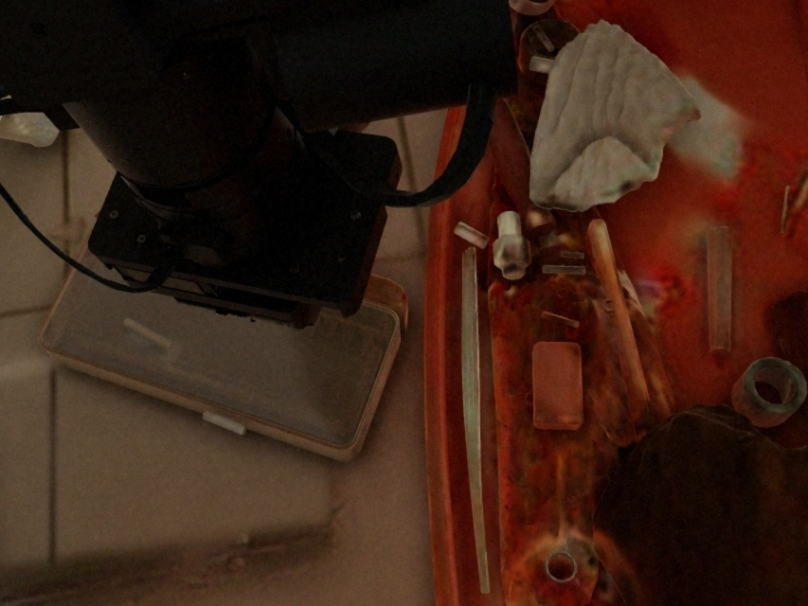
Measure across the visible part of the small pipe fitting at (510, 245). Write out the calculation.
Real size ≈ 3.6 cm
Opposite edges: (507, 211), (514, 279)
Size in the image = √((514 − 507)² + (279 − 211)²) = 68 px
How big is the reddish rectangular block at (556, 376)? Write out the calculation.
Real size ≈ 4.2 cm
Opposite edges: (556, 342), (558, 429)
Size in the image = √((558 − 556)² + (429 − 342)²) = 87 px
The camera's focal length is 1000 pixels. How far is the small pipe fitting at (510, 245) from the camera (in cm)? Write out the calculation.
Distance from the camera = focal length × real size ÷ size in the image = 1000 × 3.6 ÷ 68 = 52.9 cm
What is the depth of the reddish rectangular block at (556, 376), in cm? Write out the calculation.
Distance from the camera = focal length × real size ÷ size in the image = 1000 × 4.2 ÷ 87 = 48.3 cm
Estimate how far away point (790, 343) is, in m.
0.497
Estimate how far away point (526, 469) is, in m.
0.484
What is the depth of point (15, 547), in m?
0.507
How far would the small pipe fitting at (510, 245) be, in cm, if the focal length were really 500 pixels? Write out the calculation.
Distance from the camera = focal length × real size ÷ size in the image = 500 × 3.6 ÷ 68 = 26.5 cm
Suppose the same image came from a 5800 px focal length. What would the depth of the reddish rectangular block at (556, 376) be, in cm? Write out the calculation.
Distance from the camera = focal length × real size ÷ size in the image = 5800 × 4.2 ÷ 87 = 280.0 cm
